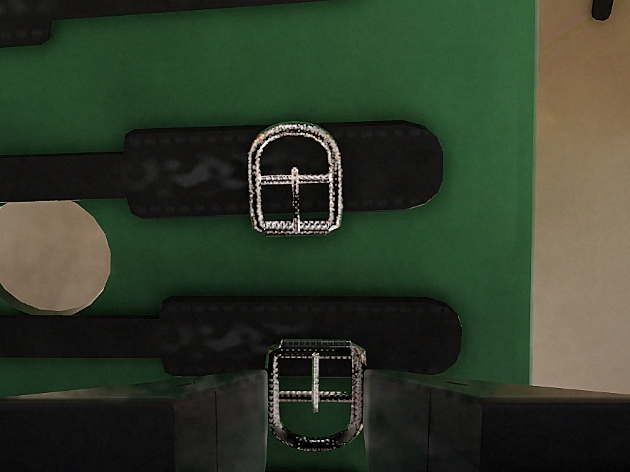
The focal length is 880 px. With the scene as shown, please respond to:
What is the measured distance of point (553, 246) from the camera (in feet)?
1.574

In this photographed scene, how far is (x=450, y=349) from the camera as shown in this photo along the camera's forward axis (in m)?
0.190

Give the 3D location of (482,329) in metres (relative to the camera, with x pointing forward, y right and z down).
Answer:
(0.192, 0.036, 0.020)

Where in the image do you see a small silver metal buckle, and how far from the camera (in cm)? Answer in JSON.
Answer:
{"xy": [253, 159], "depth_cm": 17.4}

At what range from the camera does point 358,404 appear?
0.542 feet

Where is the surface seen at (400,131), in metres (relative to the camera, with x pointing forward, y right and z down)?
(0.176, 0.017, -0.021)

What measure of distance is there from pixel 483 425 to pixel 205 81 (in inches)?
4.10

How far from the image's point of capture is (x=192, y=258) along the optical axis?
186mm

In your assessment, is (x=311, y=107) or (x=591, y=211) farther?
(x=591, y=211)

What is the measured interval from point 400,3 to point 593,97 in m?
0.313

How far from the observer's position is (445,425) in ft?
0.352

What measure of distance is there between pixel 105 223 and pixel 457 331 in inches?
3.07

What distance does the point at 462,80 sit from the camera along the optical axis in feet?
0.577

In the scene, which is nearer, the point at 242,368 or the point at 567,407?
the point at 567,407

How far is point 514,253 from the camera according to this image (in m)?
0.187

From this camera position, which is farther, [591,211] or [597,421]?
[591,211]

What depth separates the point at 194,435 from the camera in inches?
4.03

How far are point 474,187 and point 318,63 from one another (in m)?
0.041
